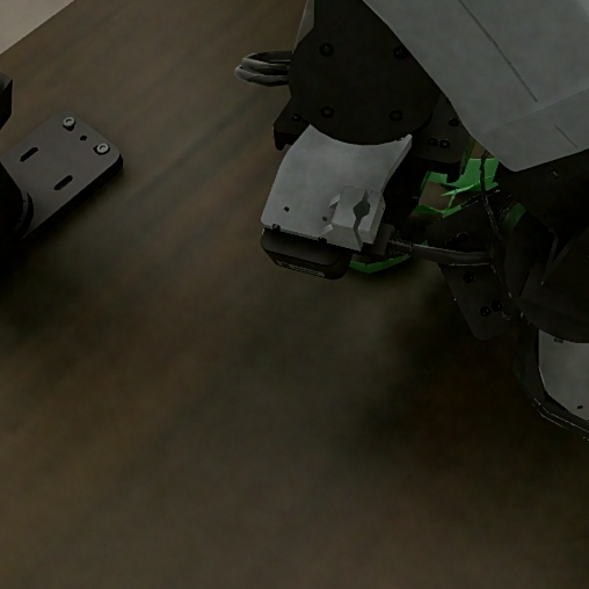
From the viewpoint of this photo, point (129, 427) is 43.0 centimetres away.
Point (427, 478) sits 40.2 centimetres from the camera.
Measured in 3D, the distance from point (188, 494) to point (341, 187) is 19.5 centimetres.
Along the depth axis, point (188, 494) lies beyond point (341, 187) by 6.5 centimetres.
